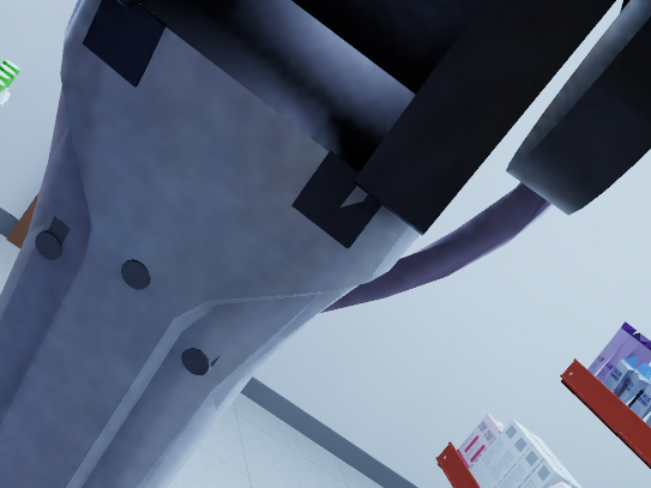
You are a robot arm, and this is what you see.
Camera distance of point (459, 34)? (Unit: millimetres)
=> Point (459, 34) sits about 132 mm away.
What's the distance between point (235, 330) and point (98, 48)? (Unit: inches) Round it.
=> 2 in
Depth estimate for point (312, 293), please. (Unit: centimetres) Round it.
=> Estimated at 16 cm.
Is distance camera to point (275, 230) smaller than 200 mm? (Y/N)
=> Y
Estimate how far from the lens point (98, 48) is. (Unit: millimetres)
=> That's 157 mm.
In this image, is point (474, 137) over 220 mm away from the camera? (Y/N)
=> N
